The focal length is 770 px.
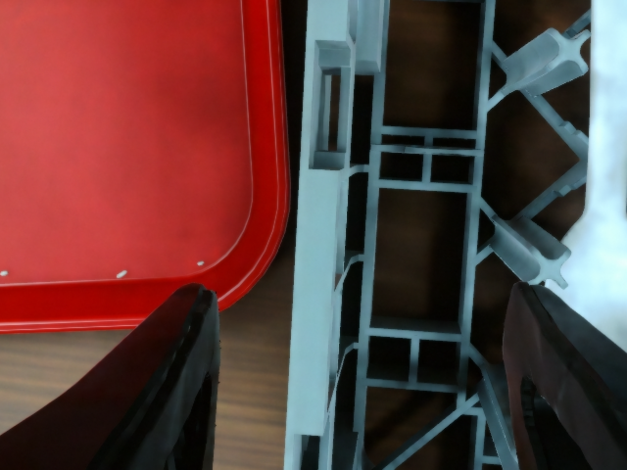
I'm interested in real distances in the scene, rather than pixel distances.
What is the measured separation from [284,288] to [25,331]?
96 millimetres

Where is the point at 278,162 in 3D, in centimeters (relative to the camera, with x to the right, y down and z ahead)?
(-1.2, -2.5, 26.6)

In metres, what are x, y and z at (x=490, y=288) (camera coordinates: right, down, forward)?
(0.065, 0.020, 0.283)

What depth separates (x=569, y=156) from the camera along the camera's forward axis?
0.27m

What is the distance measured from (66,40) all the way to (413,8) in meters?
0.13

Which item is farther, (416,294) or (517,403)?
(416,294)

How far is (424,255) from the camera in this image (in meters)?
0.28

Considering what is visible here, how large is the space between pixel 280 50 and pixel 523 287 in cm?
17.9

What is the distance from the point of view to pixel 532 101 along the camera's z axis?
0.26 meters

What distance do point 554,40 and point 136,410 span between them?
144 mm

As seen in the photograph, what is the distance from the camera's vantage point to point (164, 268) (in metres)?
0.29

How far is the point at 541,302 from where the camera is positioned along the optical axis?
99mm

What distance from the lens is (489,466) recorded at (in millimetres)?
291

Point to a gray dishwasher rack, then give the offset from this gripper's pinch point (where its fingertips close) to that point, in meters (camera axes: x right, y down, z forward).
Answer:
[361, 35], offset (0.006, -0.069, 0.106)

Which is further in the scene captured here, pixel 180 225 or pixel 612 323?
pixel 180 225

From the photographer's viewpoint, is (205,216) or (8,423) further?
(8,423)

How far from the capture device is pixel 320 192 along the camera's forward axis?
0.601 feet

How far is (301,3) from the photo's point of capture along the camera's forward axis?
0.914ft
